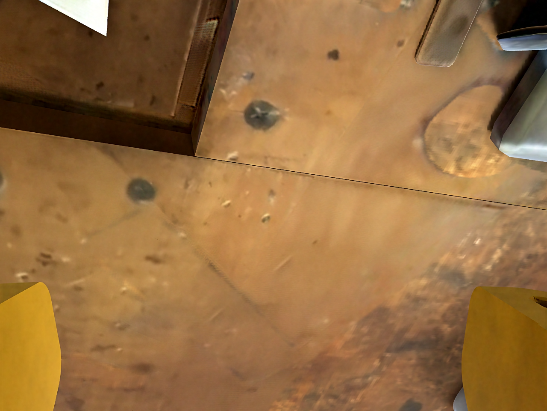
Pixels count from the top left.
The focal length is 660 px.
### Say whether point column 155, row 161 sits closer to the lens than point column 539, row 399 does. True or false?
false

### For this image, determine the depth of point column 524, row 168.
7.6 inches

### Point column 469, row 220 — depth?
8.0 inches

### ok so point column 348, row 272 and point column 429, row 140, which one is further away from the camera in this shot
point column 348, row 272

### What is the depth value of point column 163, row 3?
6.0 inches

